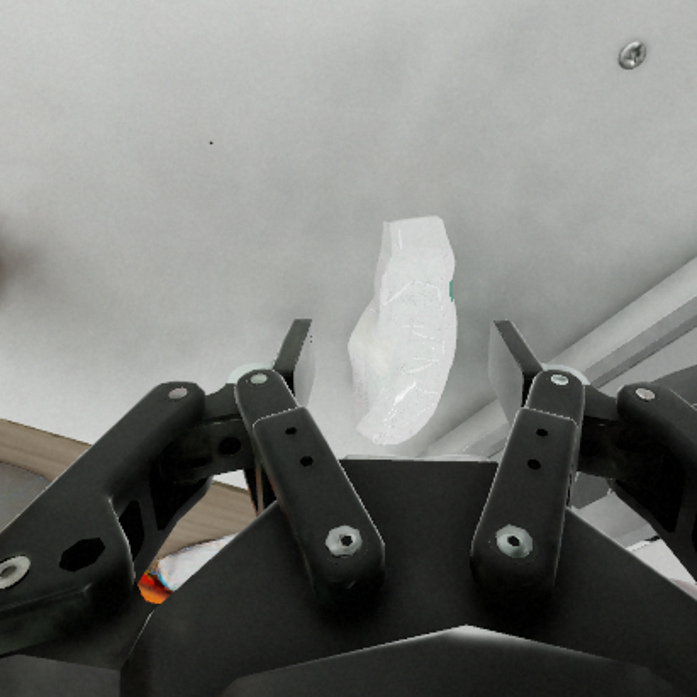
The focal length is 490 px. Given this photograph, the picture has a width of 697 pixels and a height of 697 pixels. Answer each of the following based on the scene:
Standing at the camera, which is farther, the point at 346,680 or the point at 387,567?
the point at 387,567

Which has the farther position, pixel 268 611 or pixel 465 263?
pixel 465 263

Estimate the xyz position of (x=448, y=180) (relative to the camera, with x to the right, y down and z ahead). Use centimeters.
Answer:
(3.0, -5.2, 13.8)

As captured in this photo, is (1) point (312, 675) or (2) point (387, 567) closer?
(1) point (312, 675)

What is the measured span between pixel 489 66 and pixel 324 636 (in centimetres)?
12.2

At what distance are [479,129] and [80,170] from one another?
0.386 ft

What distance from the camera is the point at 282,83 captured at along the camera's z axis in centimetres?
11.7

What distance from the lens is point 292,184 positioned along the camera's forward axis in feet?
0.463

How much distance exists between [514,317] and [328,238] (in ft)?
0.256

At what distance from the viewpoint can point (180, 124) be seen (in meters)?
0.128

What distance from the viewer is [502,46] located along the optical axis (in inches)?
4.20

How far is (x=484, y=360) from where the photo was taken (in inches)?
7.93

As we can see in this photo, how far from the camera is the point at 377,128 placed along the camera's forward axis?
12.6 cm

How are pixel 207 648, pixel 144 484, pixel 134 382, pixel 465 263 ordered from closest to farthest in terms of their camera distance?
pixel 207 648
pixel 144 484
pixel 465 263
pixel 134 382

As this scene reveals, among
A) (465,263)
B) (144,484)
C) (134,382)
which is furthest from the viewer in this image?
(134,382)

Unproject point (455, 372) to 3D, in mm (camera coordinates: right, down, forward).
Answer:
(45, 6, 208)

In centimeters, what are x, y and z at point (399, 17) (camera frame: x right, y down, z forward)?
(1.2, -8.2, 10.3)

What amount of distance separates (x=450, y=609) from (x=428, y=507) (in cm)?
1.8

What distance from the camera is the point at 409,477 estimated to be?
10.1 centimetres

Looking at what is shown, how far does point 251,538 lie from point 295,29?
4.31 inches

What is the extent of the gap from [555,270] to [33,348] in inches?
7.89

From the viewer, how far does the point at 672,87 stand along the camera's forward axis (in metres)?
0.112

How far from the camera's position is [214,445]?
0.128 meters
